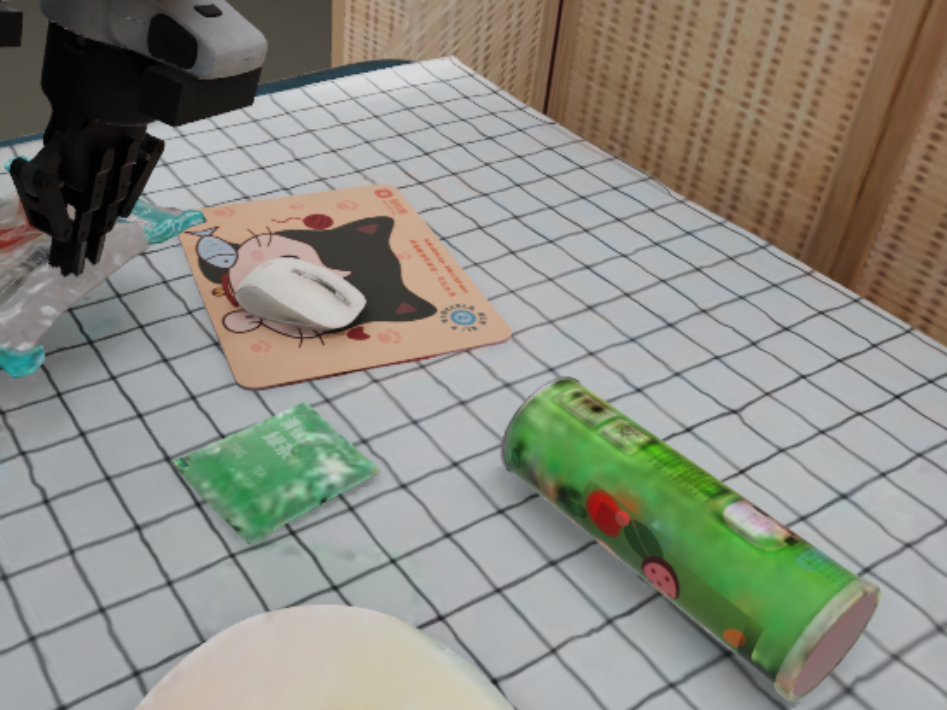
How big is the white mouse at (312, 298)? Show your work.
Actual size ≈ 9.2 cm
Endpoints: (243, 278), (361, 312)
Size in the image = √((361 - 243)² + (312 - 278)²) = 123 px
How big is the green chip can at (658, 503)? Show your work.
Actual size ≈ 19.5 cm
Endpoints: (527, 397), (808, 624)
Size in the image = √((808 - 527)² + (624 - 397)²) = 361 px
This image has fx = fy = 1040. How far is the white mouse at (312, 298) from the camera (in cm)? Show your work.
Depth = focal length × actual size / size in the image = 1040 × 9.2 / 123 = 77.8 cm
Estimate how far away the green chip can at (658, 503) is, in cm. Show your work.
Depth = focal length × actual size / size in the image = 1040 × 19.5 / 361 = 56.2 cm
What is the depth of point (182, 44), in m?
0.57
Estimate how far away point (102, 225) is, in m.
0.69
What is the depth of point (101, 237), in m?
0.69
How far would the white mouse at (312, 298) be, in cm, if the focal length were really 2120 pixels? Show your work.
Depth = focal length × actual size / size in the image = 2120 × 9.2 / 123 = 158.6 cm
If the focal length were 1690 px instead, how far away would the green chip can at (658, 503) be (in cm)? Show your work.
Depth = focal length × actual size / size in the image = 1690 × 19.5 / 361 = 91.3 cm
